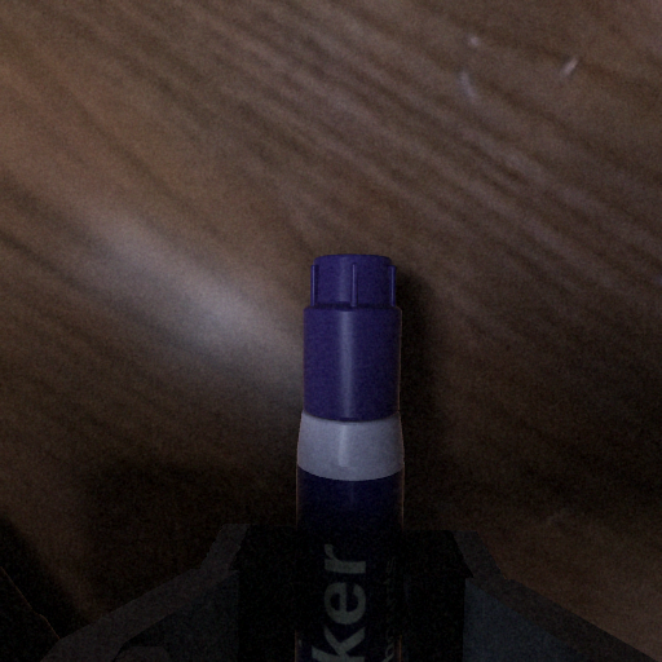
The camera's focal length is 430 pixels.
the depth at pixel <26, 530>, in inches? 4.2 in
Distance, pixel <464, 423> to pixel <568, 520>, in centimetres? 3.4 cm
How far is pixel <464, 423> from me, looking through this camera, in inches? 4.0 in
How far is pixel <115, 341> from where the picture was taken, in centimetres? 10.4 cm
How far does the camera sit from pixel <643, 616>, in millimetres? 104 mm
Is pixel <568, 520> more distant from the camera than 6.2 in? No
